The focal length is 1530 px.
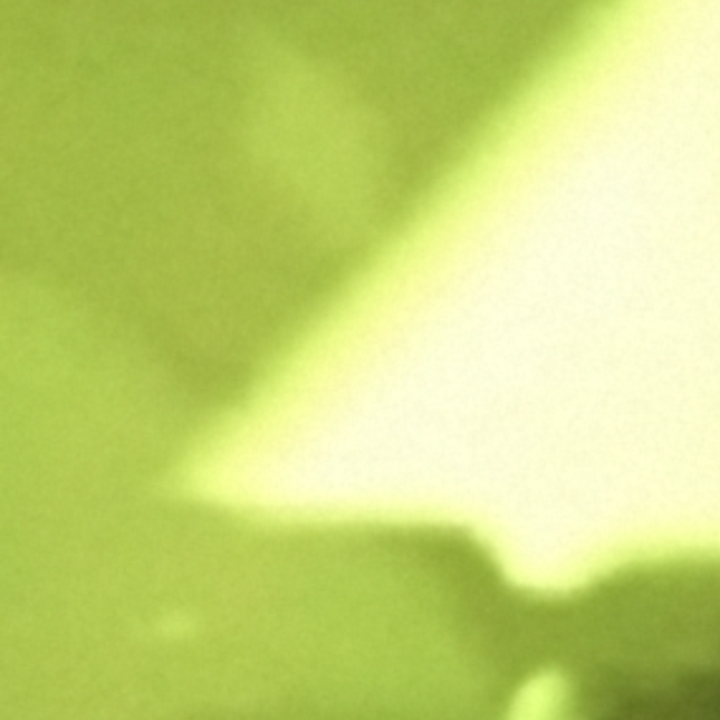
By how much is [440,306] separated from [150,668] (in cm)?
2.5

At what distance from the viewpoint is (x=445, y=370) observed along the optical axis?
78 mm

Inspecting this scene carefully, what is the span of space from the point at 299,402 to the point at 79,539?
0.045ft

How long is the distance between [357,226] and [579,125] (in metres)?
0.012

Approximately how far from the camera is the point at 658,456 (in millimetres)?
79

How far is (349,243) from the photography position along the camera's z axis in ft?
0.248

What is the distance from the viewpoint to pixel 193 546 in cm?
8.0

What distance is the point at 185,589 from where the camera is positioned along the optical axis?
81mm

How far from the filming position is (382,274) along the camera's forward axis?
7.6 centimetres

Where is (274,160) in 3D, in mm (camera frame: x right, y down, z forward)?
(-4, -10, 74)

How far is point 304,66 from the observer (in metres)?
0.073

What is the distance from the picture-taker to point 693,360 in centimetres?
7.8

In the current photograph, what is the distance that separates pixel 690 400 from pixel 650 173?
0.47 inches

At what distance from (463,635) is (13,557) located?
0.024 meters

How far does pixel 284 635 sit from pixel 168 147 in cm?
2.6

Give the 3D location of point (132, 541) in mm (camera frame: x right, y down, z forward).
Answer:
(-12, 10, 80)

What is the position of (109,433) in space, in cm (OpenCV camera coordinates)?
(-1.3, 0.4, 7.8)

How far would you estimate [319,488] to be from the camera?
7.9cm
